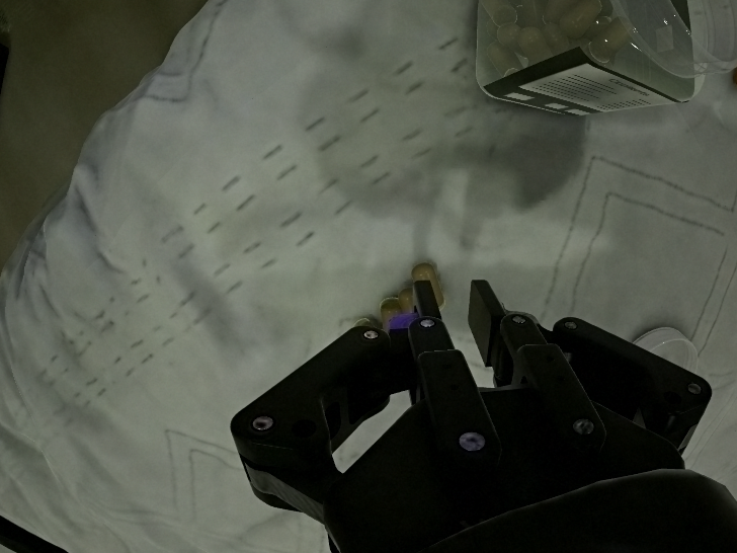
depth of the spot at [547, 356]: 0.096m
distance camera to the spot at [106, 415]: 0.242m
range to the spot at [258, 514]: 0.262m
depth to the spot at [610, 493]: 0.036m
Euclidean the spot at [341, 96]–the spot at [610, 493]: 0.175m
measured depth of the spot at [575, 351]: 0.114m
